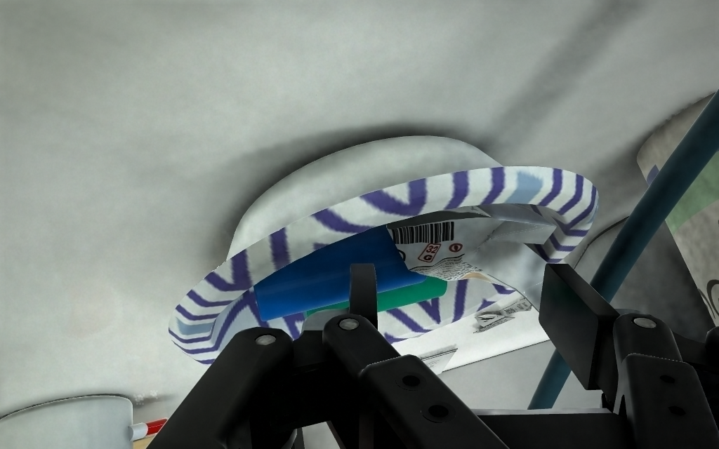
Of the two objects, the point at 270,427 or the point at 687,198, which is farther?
the point at 687,198

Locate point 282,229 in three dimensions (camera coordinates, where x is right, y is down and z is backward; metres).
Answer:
(-0.018, 0.001, -0.124)

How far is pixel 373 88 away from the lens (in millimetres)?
142

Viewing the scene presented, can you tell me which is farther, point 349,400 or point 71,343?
point 71,343

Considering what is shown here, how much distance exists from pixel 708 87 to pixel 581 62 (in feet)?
0.240

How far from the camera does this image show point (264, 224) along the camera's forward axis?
15.2 cm

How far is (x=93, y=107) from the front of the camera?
0.120 metres

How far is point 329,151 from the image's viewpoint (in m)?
0.162

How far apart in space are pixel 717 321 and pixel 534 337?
1.338 ft

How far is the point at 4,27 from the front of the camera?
3.83 inches

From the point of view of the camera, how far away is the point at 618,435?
0.298 feet

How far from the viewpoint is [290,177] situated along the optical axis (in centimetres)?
15.9

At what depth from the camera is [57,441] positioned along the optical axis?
286 millimetres

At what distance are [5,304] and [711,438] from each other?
0.690 ft

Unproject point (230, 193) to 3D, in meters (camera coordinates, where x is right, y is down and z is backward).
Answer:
(-0.041, -0.010, -0.166)

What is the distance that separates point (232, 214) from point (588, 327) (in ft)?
0.377

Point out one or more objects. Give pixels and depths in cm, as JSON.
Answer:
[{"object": "power cord", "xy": [704, 130], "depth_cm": 12.6}]

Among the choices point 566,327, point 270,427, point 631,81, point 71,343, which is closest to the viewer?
point 270,427
